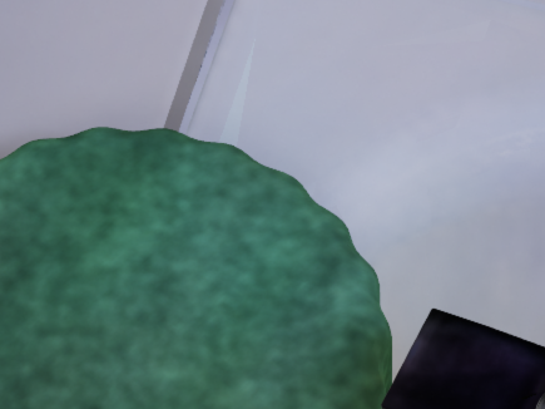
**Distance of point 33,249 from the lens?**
~53.6 centimeters

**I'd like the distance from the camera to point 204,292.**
~53.0 centimeters

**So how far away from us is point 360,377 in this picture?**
~51.9 centimeters

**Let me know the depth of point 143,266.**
~53.4 centimeters

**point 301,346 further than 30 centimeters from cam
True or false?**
True

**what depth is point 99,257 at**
~53.5 centimeters

